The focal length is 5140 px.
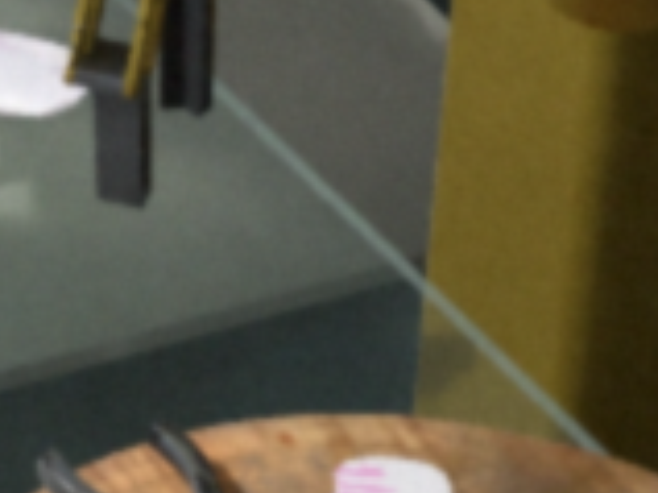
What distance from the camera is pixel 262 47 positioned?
4023 millimetres

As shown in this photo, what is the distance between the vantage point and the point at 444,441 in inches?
85.49

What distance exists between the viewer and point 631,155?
2.67m

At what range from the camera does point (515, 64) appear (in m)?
2.70

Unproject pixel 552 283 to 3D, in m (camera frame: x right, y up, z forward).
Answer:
(0.118, -0.020, 2.718)

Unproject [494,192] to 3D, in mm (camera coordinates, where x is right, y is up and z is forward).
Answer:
(89, 29, 2753)

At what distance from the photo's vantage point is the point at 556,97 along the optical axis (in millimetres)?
2673

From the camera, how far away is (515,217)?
273.9cm

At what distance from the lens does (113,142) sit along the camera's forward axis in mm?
2218

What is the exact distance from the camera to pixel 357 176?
386.5 centimetres

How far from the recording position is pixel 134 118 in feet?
7.24

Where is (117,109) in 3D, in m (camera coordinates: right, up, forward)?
(-0.090, 0.059, 2.206)

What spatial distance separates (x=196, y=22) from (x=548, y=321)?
0.52 metres
